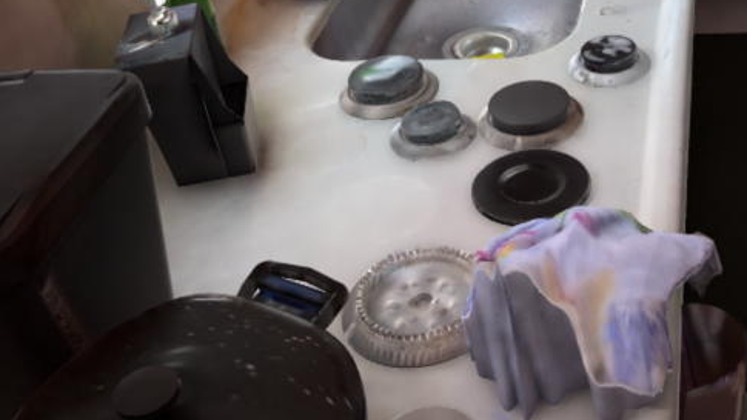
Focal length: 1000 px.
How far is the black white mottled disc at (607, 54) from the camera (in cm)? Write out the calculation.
Actual size ≈ 5.9 cm
Edge pixels: (580, 54), (635, 54)
Apparent size = 635 - 580 = 55 px
Depth = focal length * actual size / apparent size = 1000 * 5.9 / 55 = 107.3 cm
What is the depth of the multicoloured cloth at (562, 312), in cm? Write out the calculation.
Actual size ≈ 15.0 cm
Edge pixels: (471, 287), (671, 343)
Apparent size = sqrt((671 - 471)^2 + (343 - 287)^2) = 208 px
Depth = focal length * actual size / apparent size = 1000 * 15.0 / 208 = 72.1 cm
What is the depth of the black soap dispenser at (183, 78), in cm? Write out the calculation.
Actual size ≈ 18.1 cm
Edge pixels: (147, 12), (237, 176)
Apparent size = sqrt((237 - 147)^2 + (176 - 12)^2) = 187 px
Depth = focal length * actual size / apparent size = 1000 * 18.1 / 187 = 96.8 cm
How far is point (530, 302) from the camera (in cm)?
70.4
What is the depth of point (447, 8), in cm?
157.3
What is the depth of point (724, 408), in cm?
73.3
